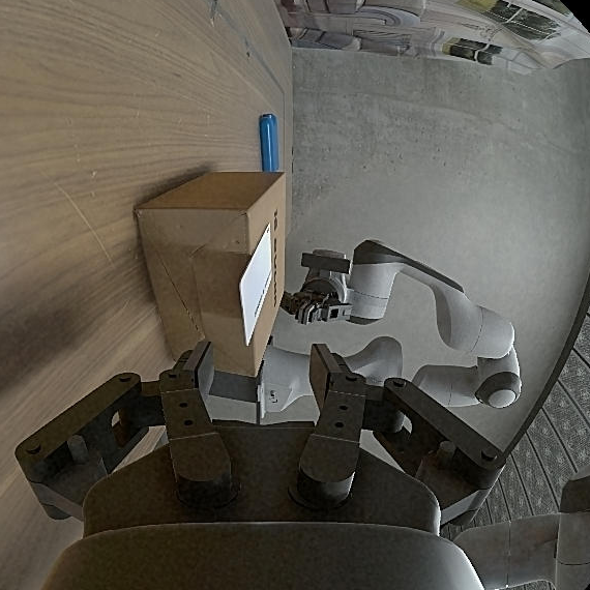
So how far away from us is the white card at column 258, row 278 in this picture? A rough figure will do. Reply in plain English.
From the viewpoint of this photo, the white card at column 258, row 278 is 0.21 m away.
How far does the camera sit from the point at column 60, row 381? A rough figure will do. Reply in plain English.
The estimated depth of the point at column 60, row 381 from the camera is 0.13 m.
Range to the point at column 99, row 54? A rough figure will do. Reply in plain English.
Measured from the camera, the point at column 99, row 54 is 0.11 m away.
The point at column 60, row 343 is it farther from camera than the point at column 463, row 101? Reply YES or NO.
NO.
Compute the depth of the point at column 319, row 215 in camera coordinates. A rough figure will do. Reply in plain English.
The depth of the point at column 319, row 215 is 1.14 m.
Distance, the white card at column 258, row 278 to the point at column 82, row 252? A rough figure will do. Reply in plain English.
The 3D distance between the white card at column 258, row 278 and the point at column 82, row 252 comes to 0.12 m.
